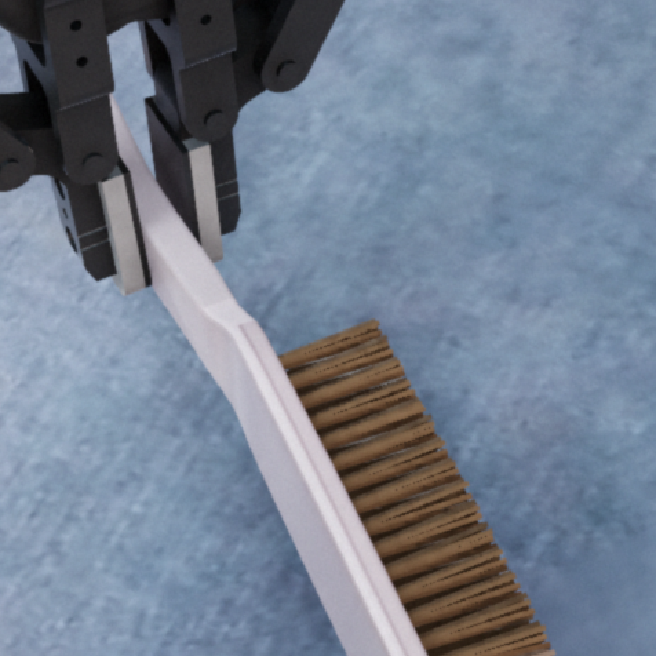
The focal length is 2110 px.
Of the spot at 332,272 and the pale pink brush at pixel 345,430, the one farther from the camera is the spot at 332,272.
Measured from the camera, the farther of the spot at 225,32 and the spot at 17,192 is the spot at 17,192.
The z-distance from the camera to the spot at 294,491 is forty-three centimetres.
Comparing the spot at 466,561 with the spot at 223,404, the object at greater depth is the spot at 223,404.
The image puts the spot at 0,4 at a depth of forty-one centimetres.
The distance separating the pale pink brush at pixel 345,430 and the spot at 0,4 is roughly eleven centimetres.
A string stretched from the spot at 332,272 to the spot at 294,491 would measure eleven centimetres.
